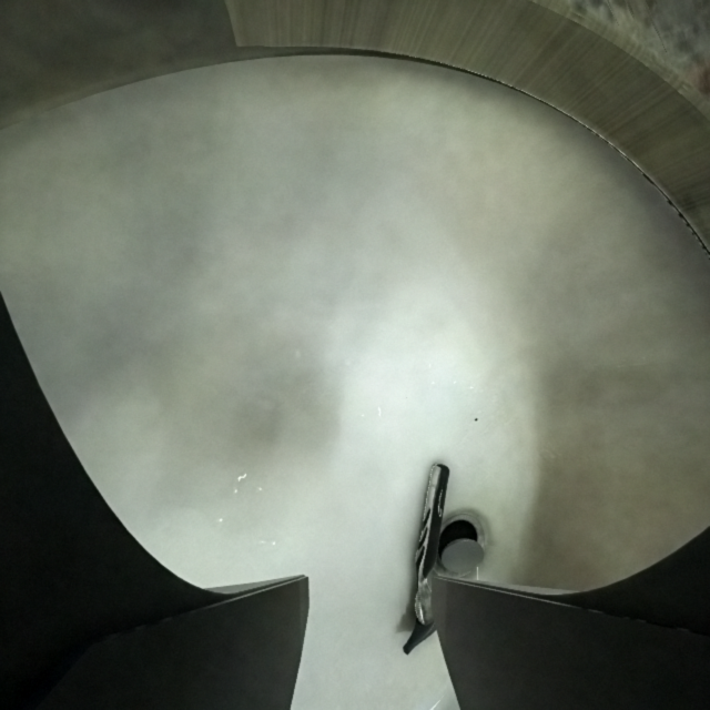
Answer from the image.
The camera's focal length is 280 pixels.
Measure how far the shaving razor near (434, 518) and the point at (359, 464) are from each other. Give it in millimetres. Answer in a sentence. Measured point to point, the shaving razor near (434, 518) and the point at (359, 464) are 72 millimeters apart.
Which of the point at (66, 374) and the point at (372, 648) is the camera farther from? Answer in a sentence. Comparing how far the point at (66, 374) and the point at (372, 648) are from the camera, the farther is the point at (372, 648).
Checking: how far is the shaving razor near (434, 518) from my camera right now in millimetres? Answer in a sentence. The distance between the lens and the shaving razor near (434, 518) is 209 millimeters.
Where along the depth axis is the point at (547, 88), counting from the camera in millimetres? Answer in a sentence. Measured from the camera, the point at (547, 88) is 74 millimeters away.
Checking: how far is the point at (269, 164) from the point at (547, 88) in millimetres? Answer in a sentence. From the point at (269, 164) to the point at (547, 88) it is 82 millimeters.
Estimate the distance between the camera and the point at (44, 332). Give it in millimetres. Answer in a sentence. Relative to the camera, the point at (44, 332) sits at a depth of 94 millimeters.
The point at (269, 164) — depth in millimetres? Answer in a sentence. From where the picture was taken, the point at (269, 164) is about 92 millimeters away.
